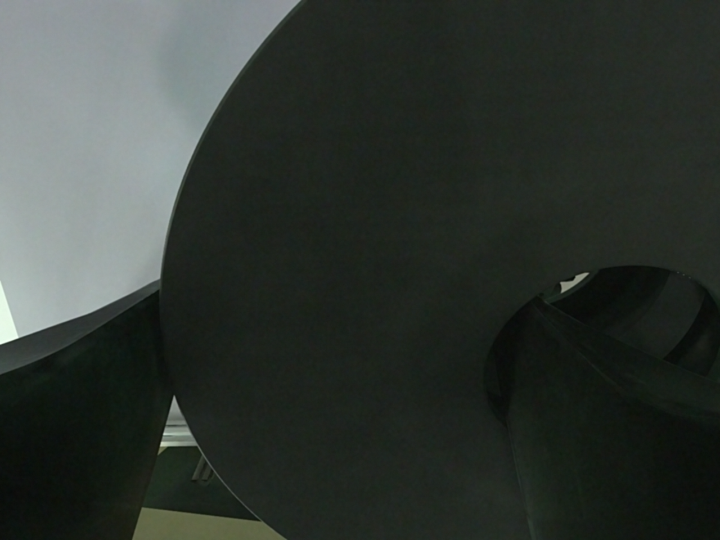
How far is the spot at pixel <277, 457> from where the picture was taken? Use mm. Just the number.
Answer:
142
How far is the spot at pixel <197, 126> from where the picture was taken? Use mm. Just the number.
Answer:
910
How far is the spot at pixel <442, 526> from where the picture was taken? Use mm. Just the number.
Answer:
157
